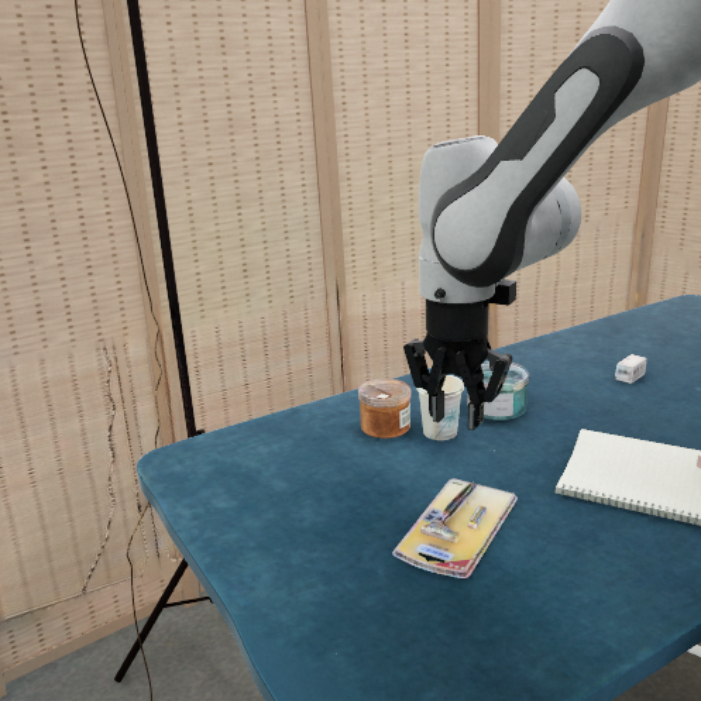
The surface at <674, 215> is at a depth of 2.06m.
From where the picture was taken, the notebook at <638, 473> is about 1.01m away.
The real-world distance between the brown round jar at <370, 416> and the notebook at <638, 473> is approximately 0.40m.
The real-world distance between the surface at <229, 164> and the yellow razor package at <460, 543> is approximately 1.02m.
